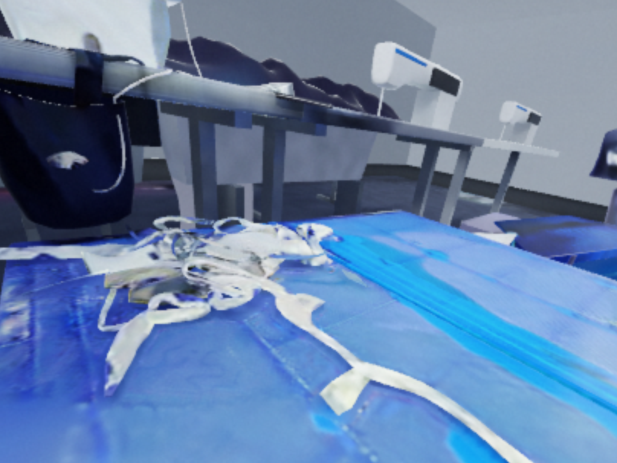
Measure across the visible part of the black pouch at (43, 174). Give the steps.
True size ≈ 17.8 cm
Endpoints: (37, 223), (54, 90)
Size in the image = √((54 − 37)² + (223 − 90)²) = 134 px
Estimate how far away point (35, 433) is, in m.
0.185
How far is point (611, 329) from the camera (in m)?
0.392
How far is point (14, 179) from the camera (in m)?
0.367
